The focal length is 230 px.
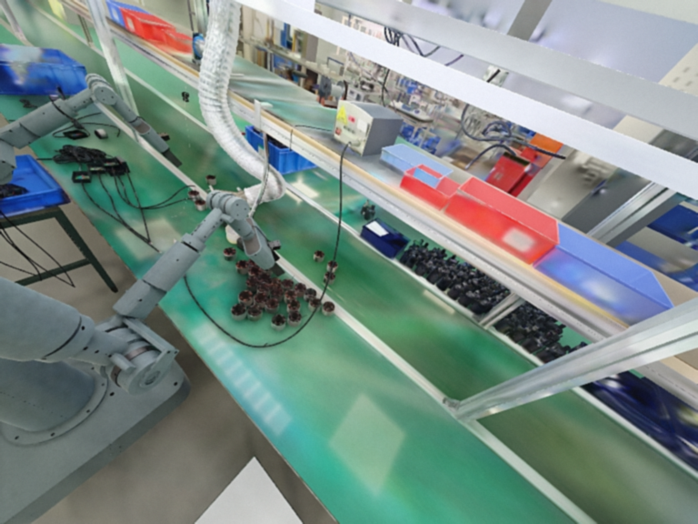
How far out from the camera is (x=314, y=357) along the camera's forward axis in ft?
2.382

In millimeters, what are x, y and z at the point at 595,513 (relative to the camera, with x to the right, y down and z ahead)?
(694, 706, 641)

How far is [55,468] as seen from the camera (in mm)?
716

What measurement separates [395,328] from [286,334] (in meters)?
0.410

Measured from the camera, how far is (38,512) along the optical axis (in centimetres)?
71.1

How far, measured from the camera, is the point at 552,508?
0.621 metres

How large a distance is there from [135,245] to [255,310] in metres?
0.519

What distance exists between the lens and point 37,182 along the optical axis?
43.36 inches

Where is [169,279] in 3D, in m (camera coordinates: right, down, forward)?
(-0.363, 0.036, 0.461)

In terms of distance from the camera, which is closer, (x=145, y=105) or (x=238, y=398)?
(x=238, y=398)

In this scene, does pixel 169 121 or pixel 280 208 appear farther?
pixel 169 121

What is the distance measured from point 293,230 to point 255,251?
510mm

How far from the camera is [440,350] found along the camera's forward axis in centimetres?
87.2

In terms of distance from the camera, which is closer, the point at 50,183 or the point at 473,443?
the point at 473,443

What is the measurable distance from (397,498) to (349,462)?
0.448 ft

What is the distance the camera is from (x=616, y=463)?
2.477ft

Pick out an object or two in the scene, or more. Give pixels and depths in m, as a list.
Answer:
- grey electrical box [359, 126]: 0.571 m
- dark blue parts bin [389, 253]: 1.153 m

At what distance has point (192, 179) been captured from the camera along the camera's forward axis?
1.183m
